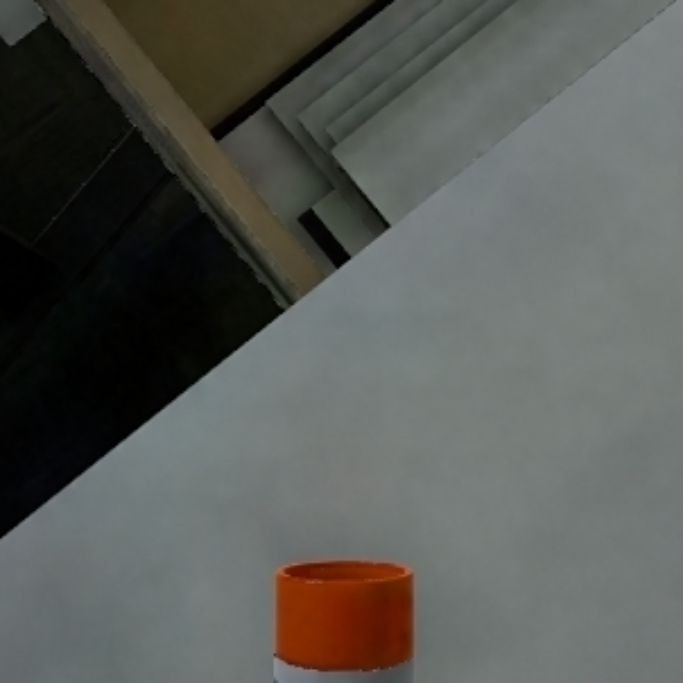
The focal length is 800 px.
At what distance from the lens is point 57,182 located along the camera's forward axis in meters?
1.14

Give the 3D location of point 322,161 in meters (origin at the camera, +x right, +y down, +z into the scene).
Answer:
(-0.009, -0.084, 0.389)

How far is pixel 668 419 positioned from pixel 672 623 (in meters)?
0.06

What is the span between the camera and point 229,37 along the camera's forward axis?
1.353ft

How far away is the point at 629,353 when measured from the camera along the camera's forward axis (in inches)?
9.14

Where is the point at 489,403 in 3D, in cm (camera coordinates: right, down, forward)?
(4.3, 1.9, 23.1)

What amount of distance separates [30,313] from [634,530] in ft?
3.08

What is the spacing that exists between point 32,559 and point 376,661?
0.423ft

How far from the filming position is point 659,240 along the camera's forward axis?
0.776 feet

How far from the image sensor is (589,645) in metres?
0.22

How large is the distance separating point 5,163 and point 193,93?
2.774ft

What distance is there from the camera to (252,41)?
0.41 meters

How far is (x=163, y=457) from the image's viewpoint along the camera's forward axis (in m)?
0.23

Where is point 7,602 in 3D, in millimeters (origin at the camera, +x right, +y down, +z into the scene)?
(-96, 75, 226)

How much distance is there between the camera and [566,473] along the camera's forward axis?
0.748 ft

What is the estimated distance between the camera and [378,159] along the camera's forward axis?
1.222 feet
